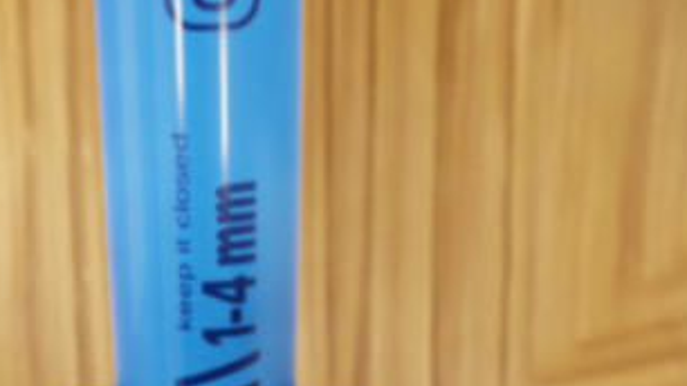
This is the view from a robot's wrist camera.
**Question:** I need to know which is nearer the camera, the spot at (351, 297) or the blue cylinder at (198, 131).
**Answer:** blue cylinder at (198, 131)

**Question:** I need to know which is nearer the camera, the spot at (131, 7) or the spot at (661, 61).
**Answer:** spot at (131, 7)

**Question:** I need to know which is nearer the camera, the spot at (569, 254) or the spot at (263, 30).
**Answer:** spot at (263, 30)

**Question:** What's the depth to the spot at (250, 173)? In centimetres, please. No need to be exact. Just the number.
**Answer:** 14

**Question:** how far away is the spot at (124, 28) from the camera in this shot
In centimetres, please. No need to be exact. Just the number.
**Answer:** 13

